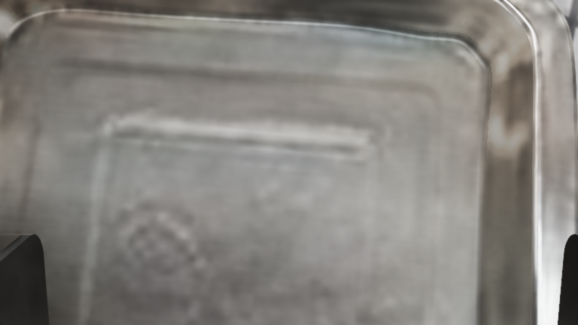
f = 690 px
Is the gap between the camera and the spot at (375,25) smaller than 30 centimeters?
yes
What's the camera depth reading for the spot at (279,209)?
20 centimeters
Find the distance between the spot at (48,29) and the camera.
21 centimeters
